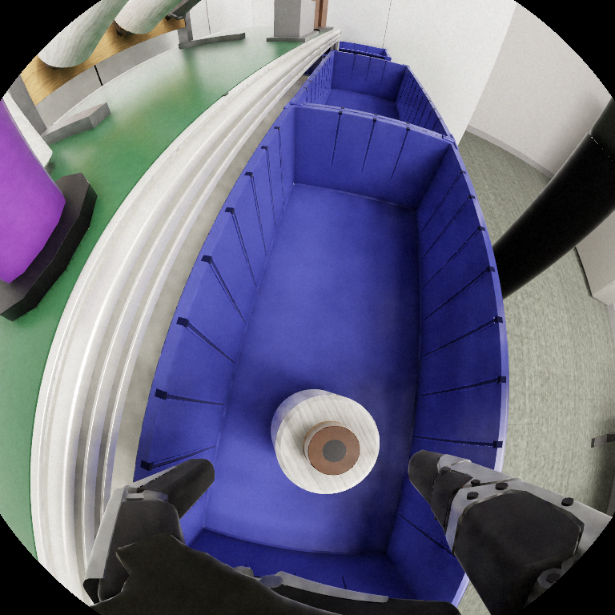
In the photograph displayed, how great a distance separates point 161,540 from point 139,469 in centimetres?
11.5

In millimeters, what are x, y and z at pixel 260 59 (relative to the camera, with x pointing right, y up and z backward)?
(-52, 274, -184)

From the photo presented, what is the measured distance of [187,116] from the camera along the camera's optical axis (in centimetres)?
11.9

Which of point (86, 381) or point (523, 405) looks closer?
point (86, 381)

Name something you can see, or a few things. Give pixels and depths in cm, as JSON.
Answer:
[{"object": "whitish cylinder", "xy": [332, 428], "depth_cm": 10.7}, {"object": "pirn block", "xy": [291, 22], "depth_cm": 21.8}, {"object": "blue bin", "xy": [346, 88], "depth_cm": 52.9}]

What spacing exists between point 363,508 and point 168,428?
0.652 ft

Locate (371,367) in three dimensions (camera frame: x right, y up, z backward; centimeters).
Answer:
(6.5, -6.1, -25.0)

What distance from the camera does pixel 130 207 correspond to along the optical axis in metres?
0.09

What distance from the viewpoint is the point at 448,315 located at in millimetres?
215

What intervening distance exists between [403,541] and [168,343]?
0.846ft

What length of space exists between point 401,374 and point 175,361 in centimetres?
21.4

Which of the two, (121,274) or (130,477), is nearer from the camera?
(121,274)

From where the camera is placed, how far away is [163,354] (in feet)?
0.41

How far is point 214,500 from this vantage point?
0.19m

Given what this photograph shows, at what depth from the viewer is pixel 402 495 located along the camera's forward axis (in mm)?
194

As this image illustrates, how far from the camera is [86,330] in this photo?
0.211 feet

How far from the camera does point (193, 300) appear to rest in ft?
0.45

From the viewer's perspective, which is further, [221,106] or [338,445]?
[221,106]
